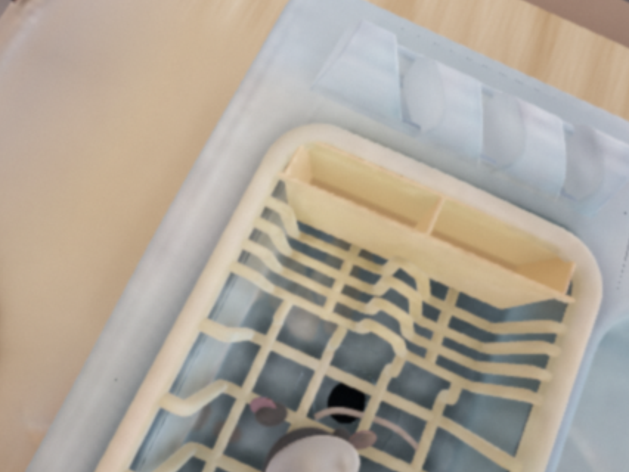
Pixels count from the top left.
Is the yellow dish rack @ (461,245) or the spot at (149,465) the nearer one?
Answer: The spot at (149,465).
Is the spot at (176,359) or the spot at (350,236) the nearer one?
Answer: The spot at (176,359).
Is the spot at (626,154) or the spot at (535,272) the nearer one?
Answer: The spot at (626,154).
